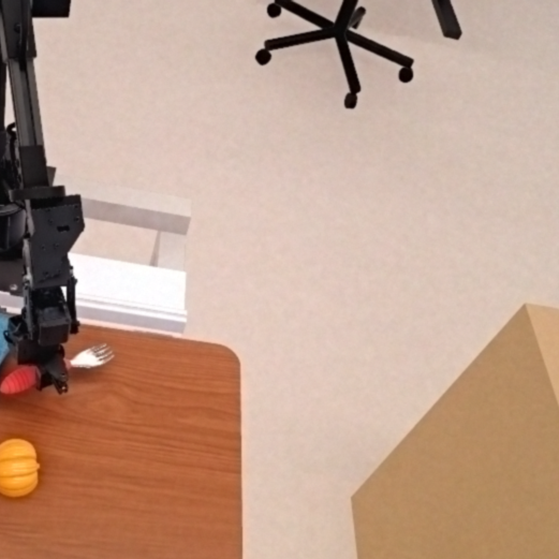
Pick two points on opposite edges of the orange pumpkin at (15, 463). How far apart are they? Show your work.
Actual span: about 5.9 cm
Edges: (15, 439), (15, 496)
Span in the image = 496 - 439 = 57 px
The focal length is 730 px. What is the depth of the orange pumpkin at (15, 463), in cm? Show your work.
Depth = focal length * actual span / span in the image = 730 * 5.9 / 57 = 75.6 cm
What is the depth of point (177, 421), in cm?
85.0
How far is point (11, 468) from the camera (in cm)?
74.0
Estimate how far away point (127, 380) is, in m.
0.869
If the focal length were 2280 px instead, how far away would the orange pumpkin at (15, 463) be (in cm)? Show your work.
Depth = focal length * actual span / span in the image = 2280 * 5.9 / 57 = 236.0 cm
